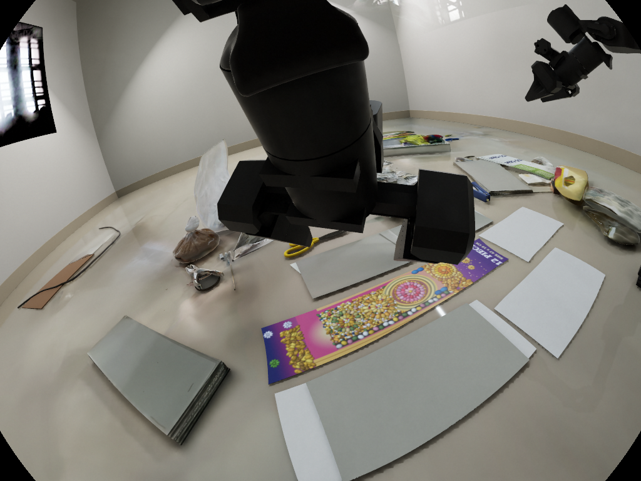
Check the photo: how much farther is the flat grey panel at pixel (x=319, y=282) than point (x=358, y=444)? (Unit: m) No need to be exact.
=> Roughly 0.25 m.
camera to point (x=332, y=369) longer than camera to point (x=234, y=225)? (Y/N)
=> Y.
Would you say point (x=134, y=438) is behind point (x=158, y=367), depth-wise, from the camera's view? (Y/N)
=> N.
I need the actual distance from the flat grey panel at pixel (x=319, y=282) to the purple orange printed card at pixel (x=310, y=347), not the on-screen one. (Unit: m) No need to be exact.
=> Roughly 0.14 m.
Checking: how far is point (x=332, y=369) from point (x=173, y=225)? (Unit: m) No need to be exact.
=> Roughly 0.92 m.
